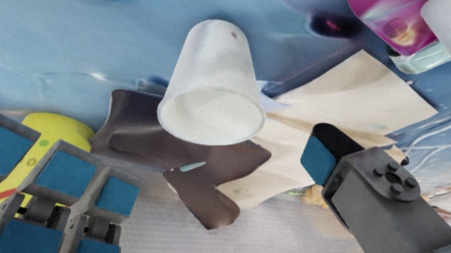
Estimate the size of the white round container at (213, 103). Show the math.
Actual size ~ 9.3 cm
Opposite edges: (199, 143), (244, 34)
Size in the image = sqrt((244 - 199)**2 + (143 - 34)**2) = 118 px
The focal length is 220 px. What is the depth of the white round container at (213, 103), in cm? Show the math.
Distance from the camera = focal length * actual size / size in the image = 220 * 9.3 / 118 = 17.3 cm
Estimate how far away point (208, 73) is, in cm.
12.5
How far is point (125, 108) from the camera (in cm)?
23.7
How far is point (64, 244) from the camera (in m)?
0.117
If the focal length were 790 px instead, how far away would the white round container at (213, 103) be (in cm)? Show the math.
Distance from the camera = focal length * actual size / size in the image = 790 * 9.3 / 118 = 62.3 cm
